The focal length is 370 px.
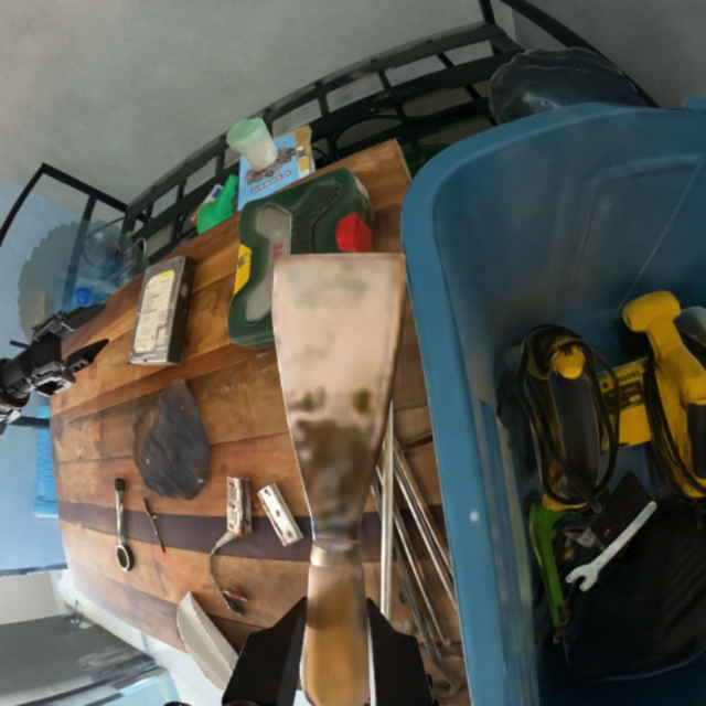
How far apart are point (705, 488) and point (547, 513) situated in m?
0.245

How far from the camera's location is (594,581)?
379mm

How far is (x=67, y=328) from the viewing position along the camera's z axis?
1.174 feet

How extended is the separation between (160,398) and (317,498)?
1.267ft

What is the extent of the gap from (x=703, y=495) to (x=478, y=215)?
0.413 meters

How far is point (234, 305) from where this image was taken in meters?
0.367

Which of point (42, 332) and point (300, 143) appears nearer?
point (42, 332)

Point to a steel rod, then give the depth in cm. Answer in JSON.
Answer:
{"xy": [387, 522], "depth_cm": 28.0}

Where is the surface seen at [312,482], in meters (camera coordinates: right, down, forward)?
(-0.013, 0.041, 0.111)

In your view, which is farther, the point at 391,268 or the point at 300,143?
the point at 300,143

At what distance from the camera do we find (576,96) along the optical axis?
421 mm

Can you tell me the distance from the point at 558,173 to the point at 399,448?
26.3cm

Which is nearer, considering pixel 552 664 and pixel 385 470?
pixel 385 470

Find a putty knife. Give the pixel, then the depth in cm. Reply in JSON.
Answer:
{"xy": [344, 409], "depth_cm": 11.4}

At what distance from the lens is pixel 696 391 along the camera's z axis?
251mm

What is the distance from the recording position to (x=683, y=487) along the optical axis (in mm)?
296

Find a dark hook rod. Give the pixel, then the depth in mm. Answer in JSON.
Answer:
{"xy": [450, 692], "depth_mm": 225}

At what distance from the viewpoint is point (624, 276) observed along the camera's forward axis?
1.244 ft

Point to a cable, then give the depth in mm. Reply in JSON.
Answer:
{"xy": [227, 590], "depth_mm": 345}

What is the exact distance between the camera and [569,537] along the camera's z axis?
0.432 m

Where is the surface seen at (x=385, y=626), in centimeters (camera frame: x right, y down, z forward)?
(0.9, 7.8, 8.4)
